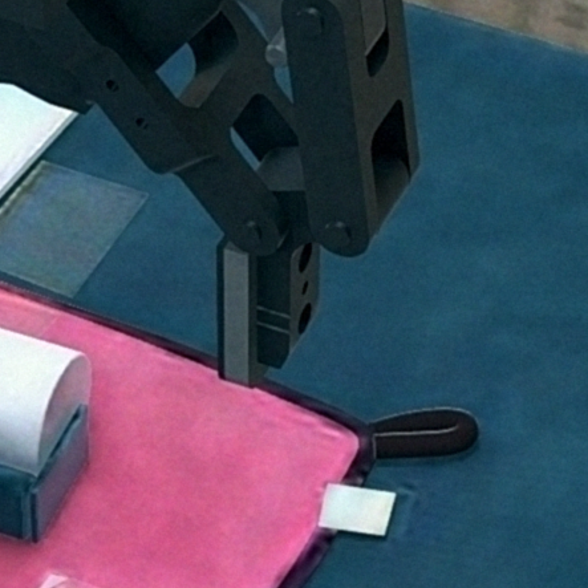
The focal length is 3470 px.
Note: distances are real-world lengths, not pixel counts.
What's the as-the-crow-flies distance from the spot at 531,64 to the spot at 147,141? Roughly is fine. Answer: 0.7 m
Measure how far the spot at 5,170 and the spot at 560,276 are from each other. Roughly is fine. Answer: 0.2 m
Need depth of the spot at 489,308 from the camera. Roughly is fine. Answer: 1.3 m
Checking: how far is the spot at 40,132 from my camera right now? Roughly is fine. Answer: 1.3 m
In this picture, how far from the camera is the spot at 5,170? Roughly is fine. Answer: 1.3 m
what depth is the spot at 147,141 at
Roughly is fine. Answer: 0.6 m
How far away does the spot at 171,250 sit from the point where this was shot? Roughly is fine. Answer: 1.3 m
